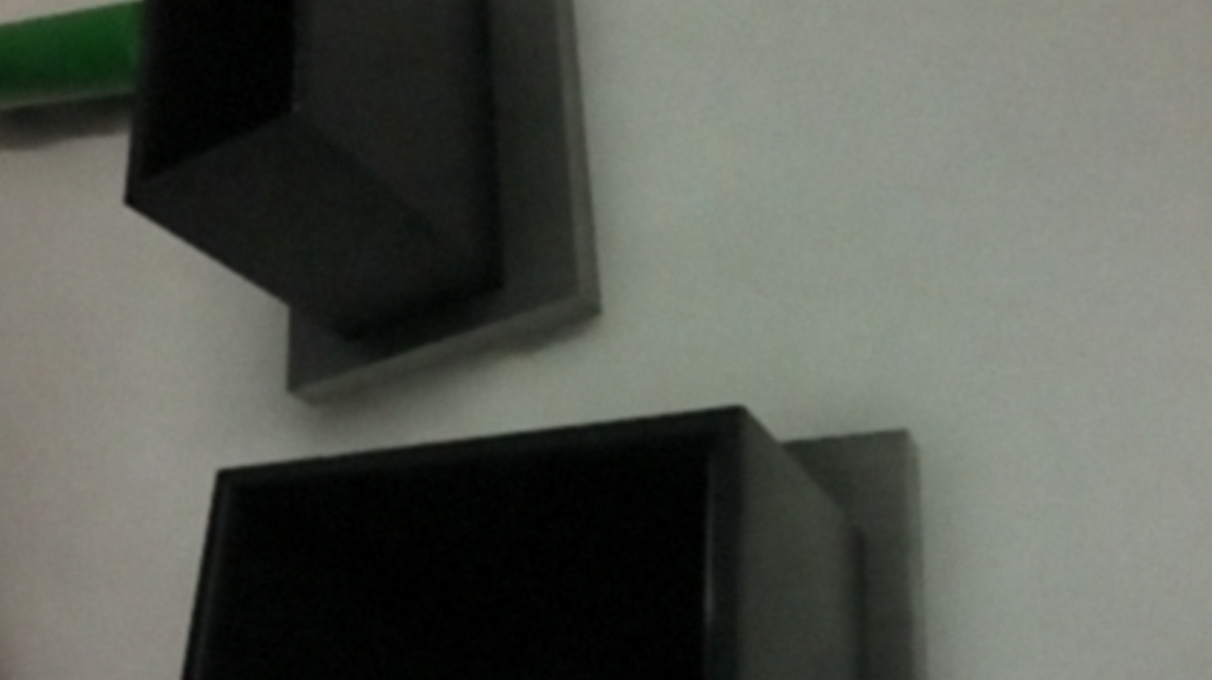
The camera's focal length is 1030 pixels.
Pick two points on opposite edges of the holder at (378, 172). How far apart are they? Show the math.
True size ≈ 5.6 cm
Opposite edges: (131, 119), (579, 77)
Size in pixels = sqrt((579 - 131)^2 + (119 - 77)^2) = 450 px
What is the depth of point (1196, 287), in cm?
10.1
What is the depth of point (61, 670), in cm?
15.5
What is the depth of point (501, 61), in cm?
14.2
